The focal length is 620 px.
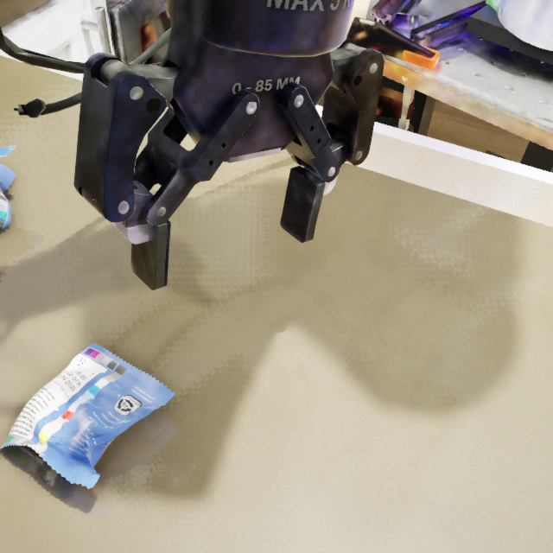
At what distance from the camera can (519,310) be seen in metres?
0.41

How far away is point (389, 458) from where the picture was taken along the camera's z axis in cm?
33.5

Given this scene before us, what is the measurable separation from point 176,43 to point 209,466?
0.683 feet

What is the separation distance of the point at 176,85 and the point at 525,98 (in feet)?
1.78

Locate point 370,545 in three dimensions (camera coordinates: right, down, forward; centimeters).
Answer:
(4.6, 13.1, 30.3)

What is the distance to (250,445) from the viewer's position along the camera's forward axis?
0.34m

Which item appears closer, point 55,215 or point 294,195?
point 294,195

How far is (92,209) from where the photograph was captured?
0.46m

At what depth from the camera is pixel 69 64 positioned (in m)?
0.30

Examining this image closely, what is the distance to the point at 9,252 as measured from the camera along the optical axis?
42.4cm

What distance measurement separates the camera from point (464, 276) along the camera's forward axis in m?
0.43

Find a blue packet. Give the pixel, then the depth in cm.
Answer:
(79, 433), 31.3 cm

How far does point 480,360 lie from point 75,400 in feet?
0.78

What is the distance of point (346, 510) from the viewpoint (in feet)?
1.03

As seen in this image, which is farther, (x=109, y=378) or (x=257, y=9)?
(x=109, y=378)

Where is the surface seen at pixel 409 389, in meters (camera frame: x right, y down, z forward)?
(0.078, 0.066, 0.366)

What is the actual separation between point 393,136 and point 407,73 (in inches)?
5.62
